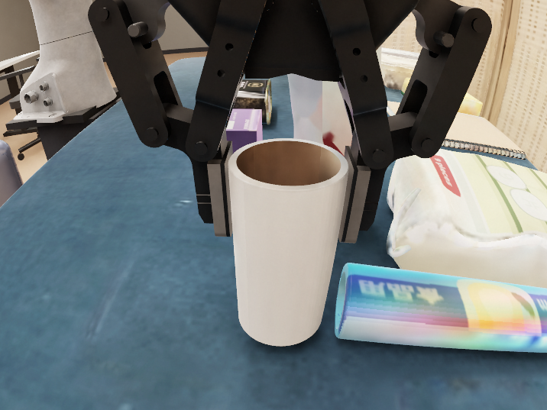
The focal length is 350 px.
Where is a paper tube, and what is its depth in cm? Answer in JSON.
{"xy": [292, 217], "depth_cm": 12.4}
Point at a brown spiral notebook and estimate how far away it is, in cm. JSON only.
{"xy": [470, 128], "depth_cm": 44.1}
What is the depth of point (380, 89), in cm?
9.5
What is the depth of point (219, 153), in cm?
12.9
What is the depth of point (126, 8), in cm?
9.6
